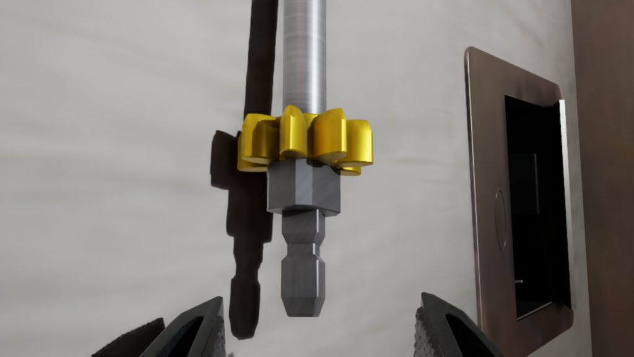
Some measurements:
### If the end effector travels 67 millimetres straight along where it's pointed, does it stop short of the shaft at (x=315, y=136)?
nope

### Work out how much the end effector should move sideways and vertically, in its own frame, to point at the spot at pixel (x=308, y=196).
1 millimetre right, then 16 millimetres up

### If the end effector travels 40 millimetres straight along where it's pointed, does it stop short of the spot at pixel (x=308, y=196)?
nope

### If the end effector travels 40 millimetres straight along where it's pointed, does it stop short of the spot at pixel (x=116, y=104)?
nope

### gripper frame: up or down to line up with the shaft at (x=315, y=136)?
up

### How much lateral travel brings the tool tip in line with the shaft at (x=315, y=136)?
2 millimetres right

